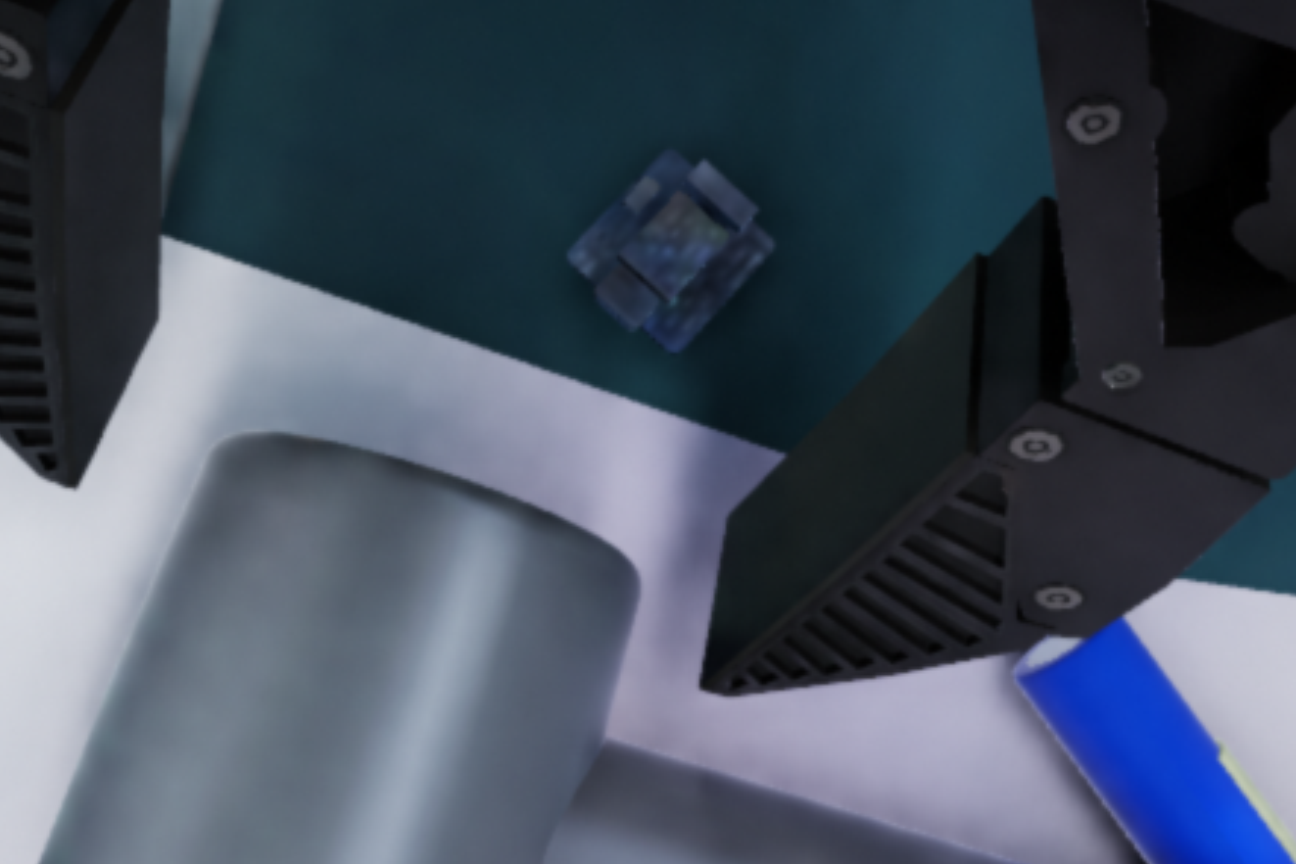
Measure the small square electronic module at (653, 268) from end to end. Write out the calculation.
Physical span: about 3.0 cm
Endpoints: (611, 315), (731, 184)
Span in the image = sqrt((731 - 611)^2 + (315 - 184)^2) = 178 px
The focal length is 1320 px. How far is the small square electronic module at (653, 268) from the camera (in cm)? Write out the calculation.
Depth = focal length * physical span / span in the image = 1320 * 3.0 / 178 = 22.2 cm
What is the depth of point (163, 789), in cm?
13.8
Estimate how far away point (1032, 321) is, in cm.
11.8
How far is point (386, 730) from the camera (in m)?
0.138
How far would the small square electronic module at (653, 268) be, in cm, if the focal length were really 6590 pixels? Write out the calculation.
Depth = focal length * physical span / span in the image = 6590 * 3.0 / 178 = 111.1 cm
